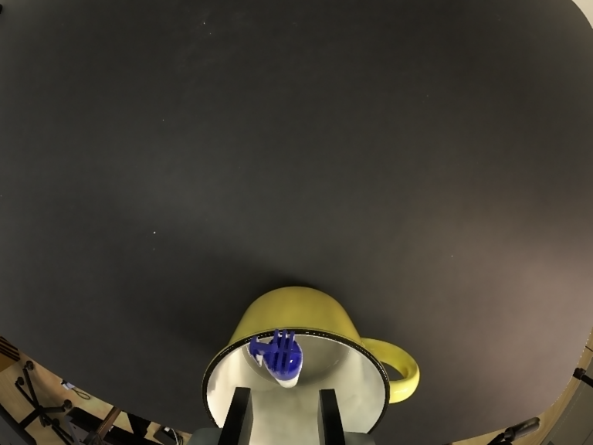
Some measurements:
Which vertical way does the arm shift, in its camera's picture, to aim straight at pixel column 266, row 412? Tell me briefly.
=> Should be down.
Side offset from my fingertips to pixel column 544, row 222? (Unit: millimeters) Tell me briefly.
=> Close to 257mm right.
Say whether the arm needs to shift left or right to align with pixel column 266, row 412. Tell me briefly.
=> Left.
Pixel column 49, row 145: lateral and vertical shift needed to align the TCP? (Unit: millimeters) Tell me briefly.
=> Move the gripper 245mm left and 156mm up.
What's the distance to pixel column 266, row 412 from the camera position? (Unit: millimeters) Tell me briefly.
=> 149mm from the camera.
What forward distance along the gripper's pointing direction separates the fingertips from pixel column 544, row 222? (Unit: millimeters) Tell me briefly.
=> About 93mm along the axis.
